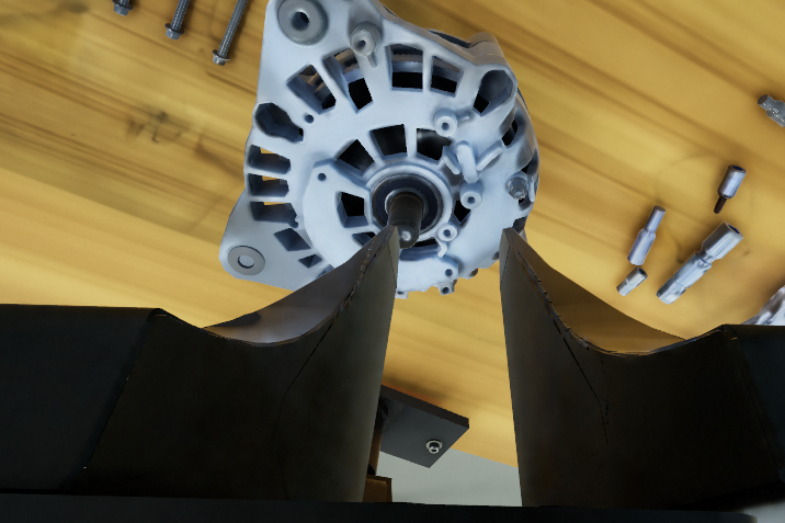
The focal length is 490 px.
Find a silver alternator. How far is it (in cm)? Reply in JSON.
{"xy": [365, 158], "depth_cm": 23.6}
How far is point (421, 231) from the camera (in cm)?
23.7
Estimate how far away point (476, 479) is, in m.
1.843
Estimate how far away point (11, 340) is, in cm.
3.2
